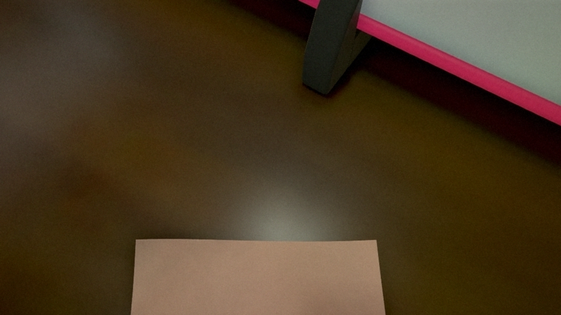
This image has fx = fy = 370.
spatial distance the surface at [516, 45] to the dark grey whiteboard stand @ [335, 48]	56 mm.
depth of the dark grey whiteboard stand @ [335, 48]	126 mm.
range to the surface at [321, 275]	115 mm.
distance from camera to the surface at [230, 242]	119 mm.
